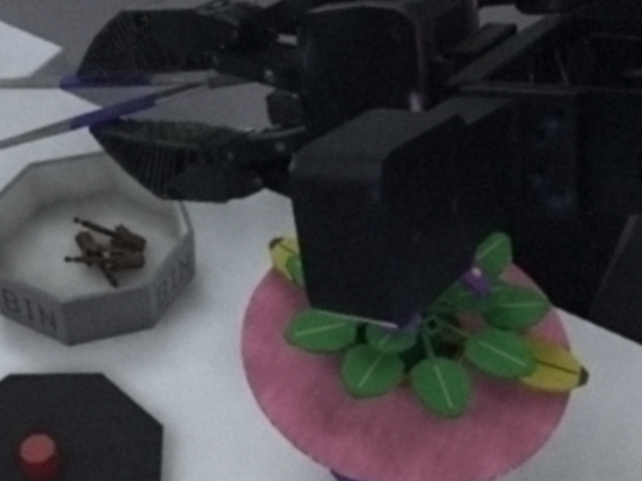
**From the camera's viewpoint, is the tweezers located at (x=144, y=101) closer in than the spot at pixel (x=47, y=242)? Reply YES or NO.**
YES

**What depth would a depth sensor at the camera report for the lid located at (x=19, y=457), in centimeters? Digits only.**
65.6

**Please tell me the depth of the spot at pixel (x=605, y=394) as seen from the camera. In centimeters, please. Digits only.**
73.2

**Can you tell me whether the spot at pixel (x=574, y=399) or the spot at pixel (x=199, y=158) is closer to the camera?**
spot at pixel (x=199, y=158)

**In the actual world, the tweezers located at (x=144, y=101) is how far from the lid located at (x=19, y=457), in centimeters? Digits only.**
31.1

